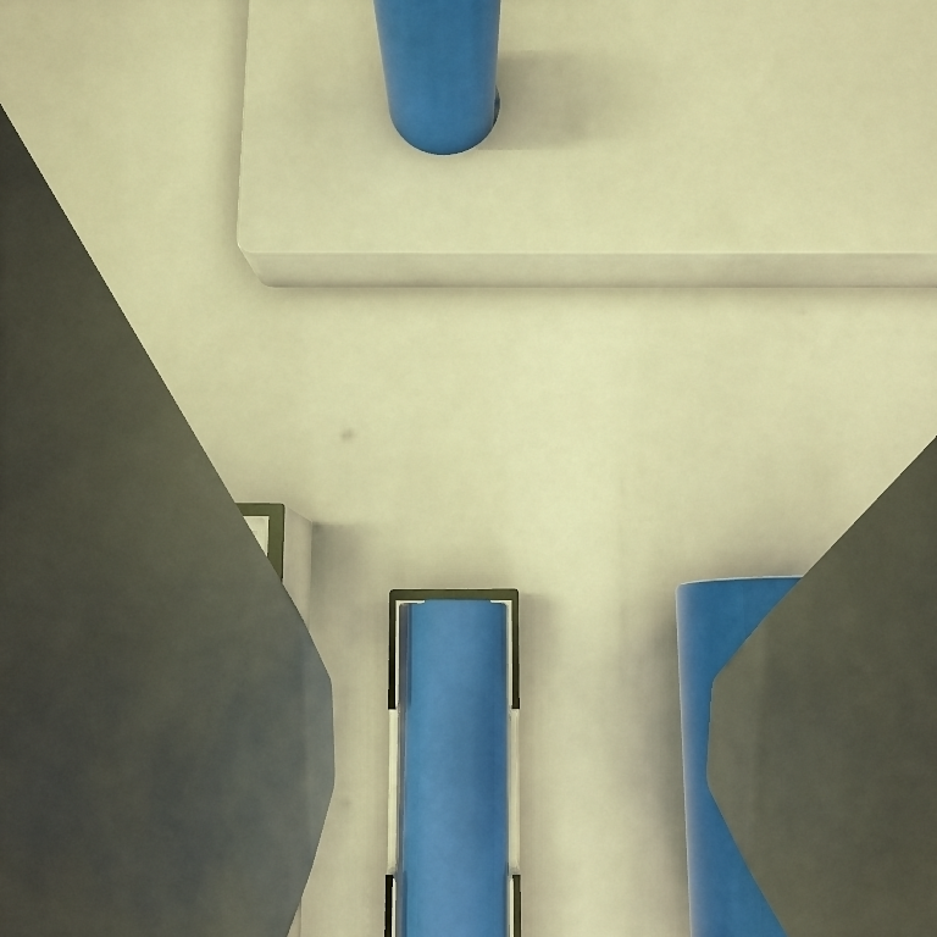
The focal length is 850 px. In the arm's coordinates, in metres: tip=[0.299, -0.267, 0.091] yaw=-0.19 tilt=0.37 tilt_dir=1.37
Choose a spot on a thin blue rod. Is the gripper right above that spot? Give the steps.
Thin blue rod: at (447, 885)
Where the gripper would land: (505, 696)
Error right in the image ≈ -0.008 m
Error up in the image ≈ -0.024 m
Image right, in the arm's axes = (cos(yaw), sin(yaw)) = (cos(-0.19), sin(-0.19)) = (0.982, -0.189)
Image up, in the arm's axes = (-sin(yaw), cos(yaw)) = (0.189, 0.982)
Move = error right × image right + error up × image up = -0.008 × (0.982, -0.189) + (-0.024) × (0.189, 0.982) = (-0.012, -0.022) m
Target = tip + move = (0.299, -0.267) + (-0.012, -0.022) = (0.287, -0.289) m
Distance to move = √((-0.012)² + (-0.022)²) = 0.025 m
Lined up (within 0.02 m)? 0.025 ≥ 0.02, so no
